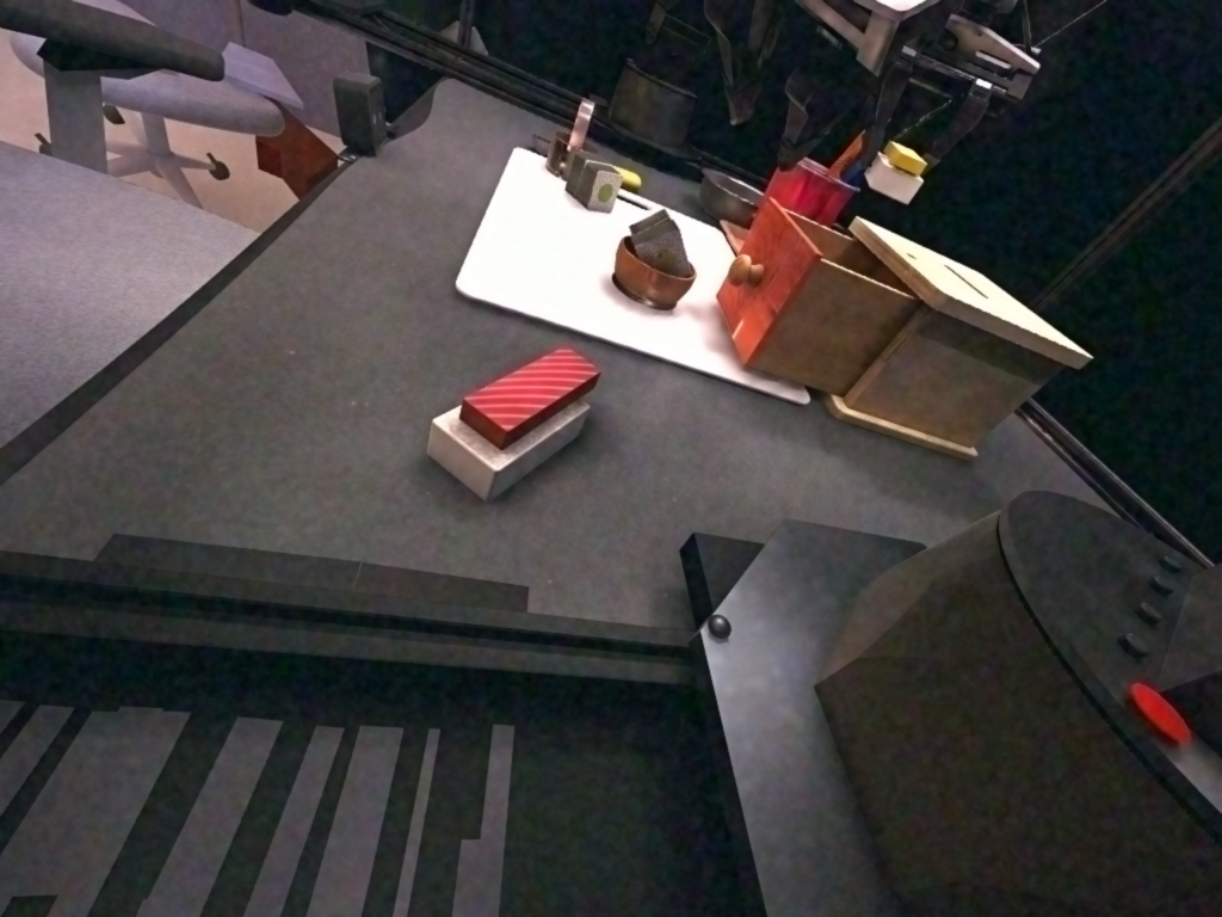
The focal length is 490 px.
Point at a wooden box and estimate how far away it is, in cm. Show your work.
Pixel: (872, 369)
Edge pixels: (734, 259), (1022, 403)
Size in pixels = sqrt((1022 - 734)**2 + (403 - 259)**2) = 322 px
Actual size ~ 25.6 cm
Depth = focal length * actual size / size in pixels = 490 * 25.6 / 322 = 39.0 cm
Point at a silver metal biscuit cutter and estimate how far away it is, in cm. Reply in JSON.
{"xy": [559, 155], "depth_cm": 52.7}
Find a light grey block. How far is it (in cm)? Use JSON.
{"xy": [494, 469], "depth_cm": 19.3}
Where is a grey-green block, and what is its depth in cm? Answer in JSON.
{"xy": [596, 178], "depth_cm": 47.8}
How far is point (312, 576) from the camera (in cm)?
16.1
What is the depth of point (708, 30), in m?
0.740
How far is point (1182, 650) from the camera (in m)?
0.111
